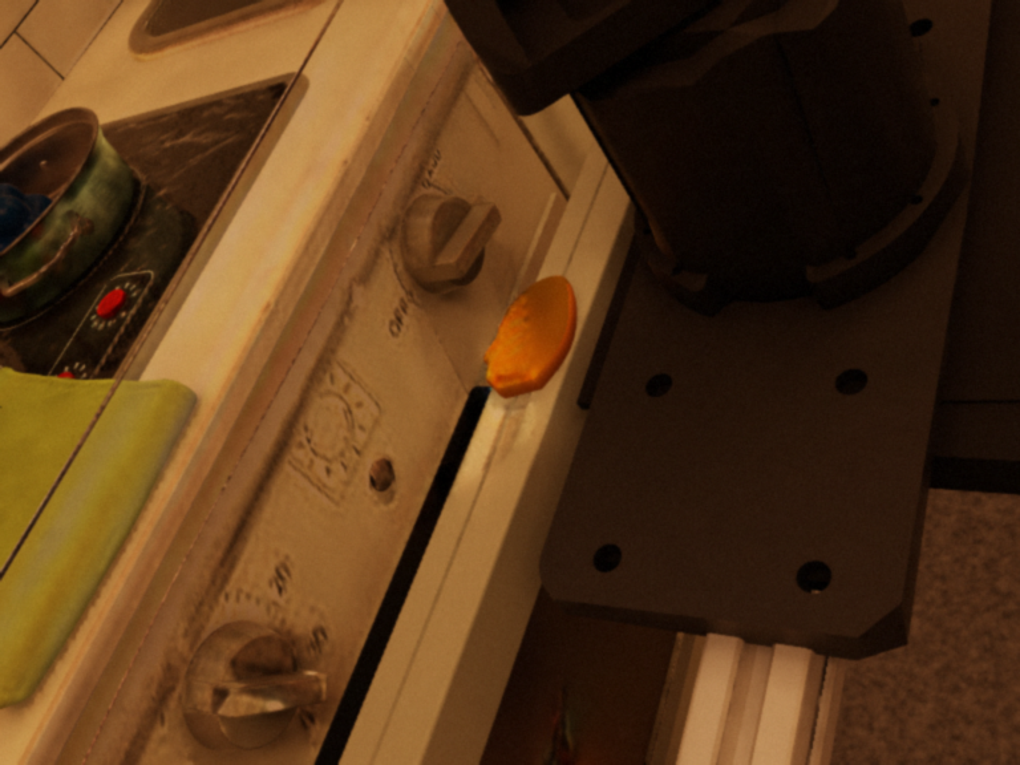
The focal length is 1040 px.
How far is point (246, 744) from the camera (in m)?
0.319
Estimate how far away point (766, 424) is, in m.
0.198
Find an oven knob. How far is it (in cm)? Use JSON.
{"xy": [237, 695], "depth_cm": 30.4}
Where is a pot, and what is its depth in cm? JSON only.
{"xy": [80, 213], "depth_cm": 39.4}
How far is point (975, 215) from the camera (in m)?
0.209
